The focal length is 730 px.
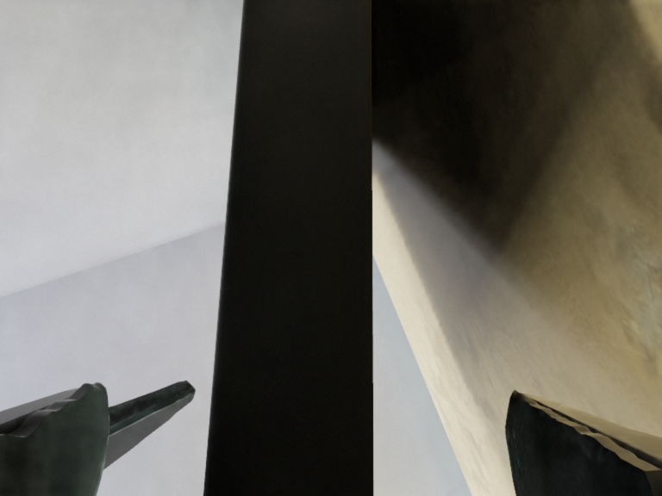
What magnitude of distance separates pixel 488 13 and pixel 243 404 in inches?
6.73

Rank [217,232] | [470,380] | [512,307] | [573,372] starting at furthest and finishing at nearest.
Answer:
[217,232] → [470,380] → [512,307] → [573,372]

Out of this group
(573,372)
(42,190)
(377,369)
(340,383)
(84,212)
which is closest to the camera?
(340,383)

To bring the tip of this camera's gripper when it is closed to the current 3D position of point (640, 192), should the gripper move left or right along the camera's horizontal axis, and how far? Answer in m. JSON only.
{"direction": "right", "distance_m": 0.083}

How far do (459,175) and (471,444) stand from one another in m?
0.222

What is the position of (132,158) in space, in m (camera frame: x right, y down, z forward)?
(-0.137, -0.062, 0.504)

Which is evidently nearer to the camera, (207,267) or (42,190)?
(42,190)

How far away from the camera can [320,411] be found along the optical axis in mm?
107

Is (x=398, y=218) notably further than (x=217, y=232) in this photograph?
No

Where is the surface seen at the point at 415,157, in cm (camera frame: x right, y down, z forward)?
(4.3, -4.6, 36.9)

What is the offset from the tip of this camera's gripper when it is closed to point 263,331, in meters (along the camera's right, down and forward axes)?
(-0.004, -0.014, -0.029)

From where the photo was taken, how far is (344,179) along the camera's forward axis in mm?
121

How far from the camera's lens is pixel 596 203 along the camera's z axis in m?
0.205

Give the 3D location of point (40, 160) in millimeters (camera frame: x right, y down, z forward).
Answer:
(-188, -56, 470)

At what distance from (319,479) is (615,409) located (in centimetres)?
16.5

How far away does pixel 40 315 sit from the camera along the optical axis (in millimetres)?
613

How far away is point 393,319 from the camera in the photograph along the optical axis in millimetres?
605

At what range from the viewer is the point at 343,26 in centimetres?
13.4

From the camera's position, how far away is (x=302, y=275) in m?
0.115

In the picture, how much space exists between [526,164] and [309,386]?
15.8 centimetres

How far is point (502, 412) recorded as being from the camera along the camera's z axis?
0.369 metres

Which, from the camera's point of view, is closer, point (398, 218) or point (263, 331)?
point (263, 331)

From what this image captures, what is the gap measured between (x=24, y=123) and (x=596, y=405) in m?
0.353

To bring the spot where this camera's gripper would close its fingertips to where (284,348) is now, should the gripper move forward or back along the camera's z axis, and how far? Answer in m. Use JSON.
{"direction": "back", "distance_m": 0.030}

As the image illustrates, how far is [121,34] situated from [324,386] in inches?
13.28

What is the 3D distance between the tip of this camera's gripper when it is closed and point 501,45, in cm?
14.2

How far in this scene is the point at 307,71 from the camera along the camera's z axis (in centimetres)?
13.0
